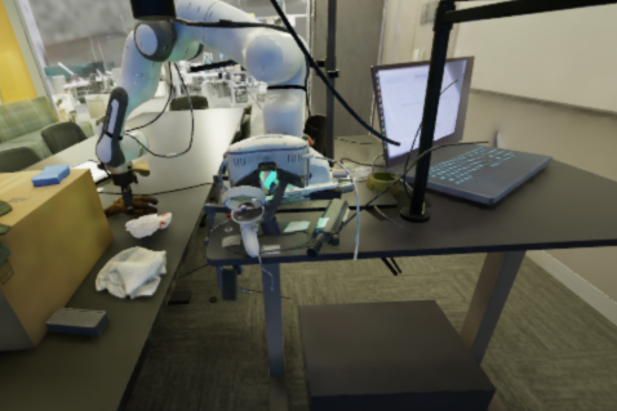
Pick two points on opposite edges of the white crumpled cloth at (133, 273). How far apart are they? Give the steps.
Physical span ≈ 19.0 cm
Endpoints: (99, 273), (166, 273)
Apparent span = 166 - 99 = 67 px
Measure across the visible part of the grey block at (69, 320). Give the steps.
Physical span ≈ 13.2 cm
Endpoints: (49, 319), (106, 324)
Apparent span = √((106 - 49)² + (324 - 319)²) = 57 px
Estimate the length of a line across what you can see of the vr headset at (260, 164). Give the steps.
Physical span ≈ 19.9 cm
Endpoints: (220, 164), (309, 164)
Apparent span = 309 - 220 = 89 px
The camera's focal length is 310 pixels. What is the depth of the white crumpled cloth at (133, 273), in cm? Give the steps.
Depth = focal length × physical span / apparent span = 310 × 19.0 / 67 = 87.9 cm
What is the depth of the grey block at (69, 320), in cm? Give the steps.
Depth = focal length × physical span / apparent span = 310 × 13.2 / 57 = 71.8 cm
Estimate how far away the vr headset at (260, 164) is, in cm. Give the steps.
Depth = focal length × physical span / apparent span = 310 × 19.9 / 89 = 69.3 cm
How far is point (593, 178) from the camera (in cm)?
95.6
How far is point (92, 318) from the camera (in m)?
0.716
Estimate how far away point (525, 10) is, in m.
0.430
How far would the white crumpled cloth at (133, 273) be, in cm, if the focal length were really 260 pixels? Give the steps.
Depth = focal length × physical span / apparent span = 260 × 19.0 / 67 = 73.7 cm
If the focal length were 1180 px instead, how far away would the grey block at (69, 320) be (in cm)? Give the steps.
Depth = focal length × physical span / apparent span = 1180 × 13.2 / 57 = 273.3 cm
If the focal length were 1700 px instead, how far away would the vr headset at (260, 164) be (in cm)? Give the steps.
Depth = focal length × physical span / apparent span = 1700 × 19.9 / 89 = 380.1 cm
